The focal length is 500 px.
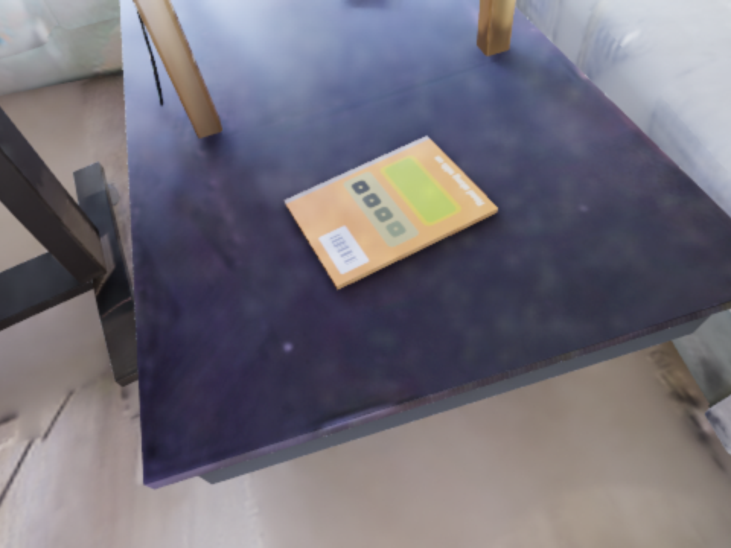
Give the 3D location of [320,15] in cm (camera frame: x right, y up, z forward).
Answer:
(-7.4, 42.3, 80.9)

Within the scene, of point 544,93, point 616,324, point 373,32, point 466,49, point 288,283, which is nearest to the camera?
point 616,324

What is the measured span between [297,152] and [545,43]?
15.02 inches

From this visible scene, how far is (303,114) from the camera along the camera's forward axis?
0.673 metres

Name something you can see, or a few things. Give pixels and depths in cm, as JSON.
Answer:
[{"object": "picture book", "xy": [352, 216], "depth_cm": 55.5}]

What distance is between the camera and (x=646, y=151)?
0.583 m

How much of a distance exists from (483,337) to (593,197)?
0.210 metres

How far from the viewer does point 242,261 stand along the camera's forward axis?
1.778 ft

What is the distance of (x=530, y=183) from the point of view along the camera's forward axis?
0.571 meters

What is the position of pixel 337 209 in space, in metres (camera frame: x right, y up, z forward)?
(-0.033, 0.074, 0.563)

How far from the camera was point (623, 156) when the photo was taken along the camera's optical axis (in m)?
0.582

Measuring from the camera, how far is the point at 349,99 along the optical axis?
2.237ft

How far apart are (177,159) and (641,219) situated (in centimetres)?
55.3

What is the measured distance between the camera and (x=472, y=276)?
509 mm

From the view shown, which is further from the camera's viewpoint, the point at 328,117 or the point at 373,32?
the point at 373,32

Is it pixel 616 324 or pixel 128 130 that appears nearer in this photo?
pixel 616 324

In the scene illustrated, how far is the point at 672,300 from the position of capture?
0.479 metres

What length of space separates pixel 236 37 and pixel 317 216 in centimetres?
43.3
